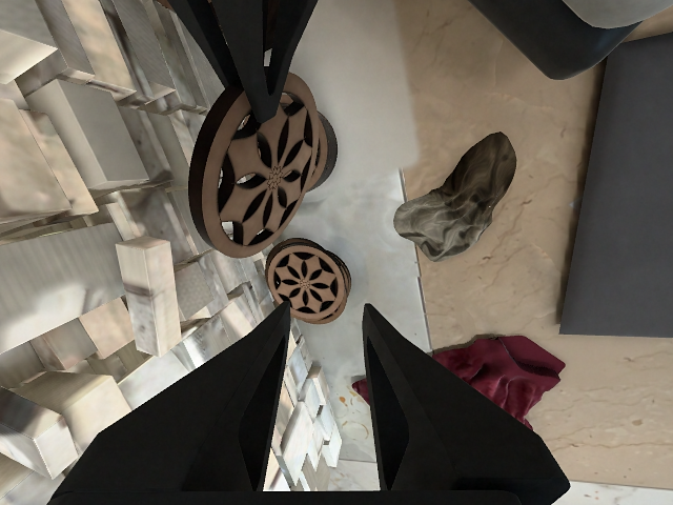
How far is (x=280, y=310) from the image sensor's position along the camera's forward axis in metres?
0.100

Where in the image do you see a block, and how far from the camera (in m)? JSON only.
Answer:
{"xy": [131, 99], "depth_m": 0.268}

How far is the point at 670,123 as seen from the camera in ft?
0.934

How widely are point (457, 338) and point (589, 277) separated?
0.219m

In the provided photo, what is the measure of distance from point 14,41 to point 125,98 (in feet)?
0.363

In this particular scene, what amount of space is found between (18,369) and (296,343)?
0.385 metres

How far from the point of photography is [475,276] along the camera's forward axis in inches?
16.79

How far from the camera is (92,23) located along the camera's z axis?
0.758ft

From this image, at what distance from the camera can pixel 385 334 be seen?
8.3cm

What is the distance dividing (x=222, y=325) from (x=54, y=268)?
7.86 inches

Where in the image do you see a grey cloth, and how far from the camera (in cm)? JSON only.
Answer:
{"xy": [486, 177], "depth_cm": 36.3}

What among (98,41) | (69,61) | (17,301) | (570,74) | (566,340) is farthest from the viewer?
(566,340)

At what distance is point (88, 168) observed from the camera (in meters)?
0.226

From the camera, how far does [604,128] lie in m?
0.307

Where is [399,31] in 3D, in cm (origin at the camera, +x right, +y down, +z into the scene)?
(8.7, -30.7, 34.0)

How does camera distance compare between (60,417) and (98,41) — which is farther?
(98,41)

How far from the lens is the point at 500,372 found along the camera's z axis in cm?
43.7

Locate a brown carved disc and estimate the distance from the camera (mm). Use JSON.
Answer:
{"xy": [229, 150], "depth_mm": 134}

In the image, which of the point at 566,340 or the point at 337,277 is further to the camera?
the point at 566,340

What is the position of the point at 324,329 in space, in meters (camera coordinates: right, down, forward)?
(-0.027, 0.170, 0.541)
